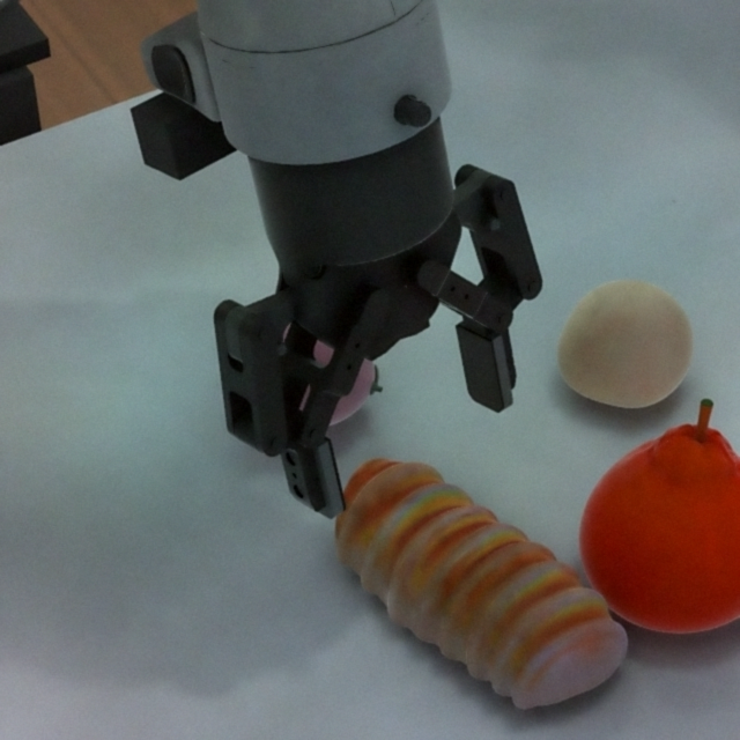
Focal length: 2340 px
[request] What's the depth to the spot at pixel x=609, y=464?
a) 47.0 cm
b) 70.6 cm
c) 159.0 cm
d) 105.9 cm
[reply] d) 105.9 cm
[request] Judge whether the spot at pixel x=460, y=688 lies more than 47 cm away from the camera.
a) No
b) Yes
[reply] b) Yes
[request] i need the depth for the orange ridged bread located at x=532, y=650
a) 93.9 cm
b) 24.7 cm
c) 60.2 cm
d) 38.5 cm
[reply] a) 93.9 cm
[request] What's the depth to the spot at pixel x=435, y=442?
a) 107.2 cm
b) 168.5 cm
c) 264.8 cm
d) 416.4 cm
[reply] a) 107.2 cm
[request] Distance of the spot at pixel x=84, y=567 from the lens?
a) 102.2 cm
b) 49.1 cm
c) 23.6 cm
[reply] a) 102.2 cm
[request] What's the camera depth reading for the spot at pixel x=199, y=696?
a) 96.9 cm
b) 50.3 cm
[reply] a) 96.9 cm
